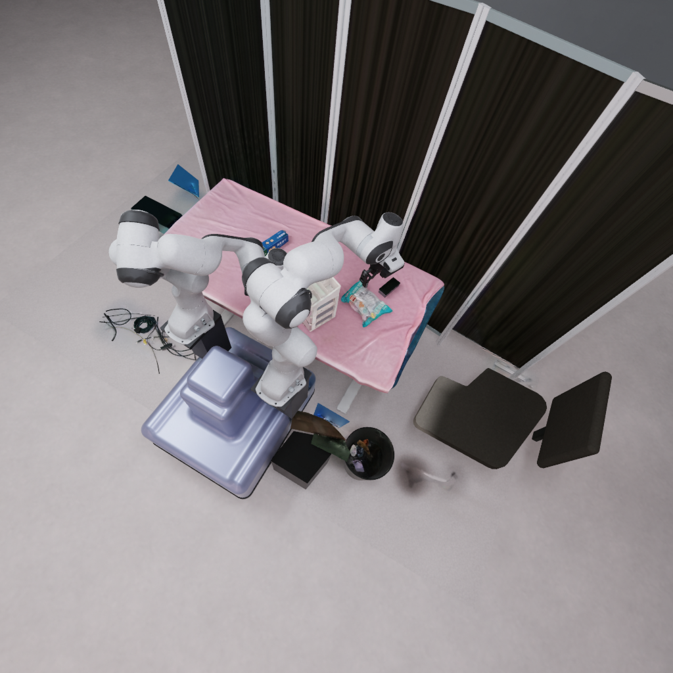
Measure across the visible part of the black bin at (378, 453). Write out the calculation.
True size: about 28.7 cm
Opposite edges: (369, 427), (369, 480)
Size in the image = 480 - 427 = 53 px
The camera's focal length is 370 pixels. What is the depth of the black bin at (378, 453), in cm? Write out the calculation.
Distance = focal length * true size / size in the image = 370 * 28.7 / 53 = 200.4 cm
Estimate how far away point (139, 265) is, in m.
1.027
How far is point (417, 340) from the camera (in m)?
1.759
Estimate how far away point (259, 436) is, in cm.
182.6
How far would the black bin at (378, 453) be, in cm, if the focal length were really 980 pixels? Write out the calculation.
Distance = focal length * true size / size in the image = 980 * 28.7 / 53 = 530.7 cm
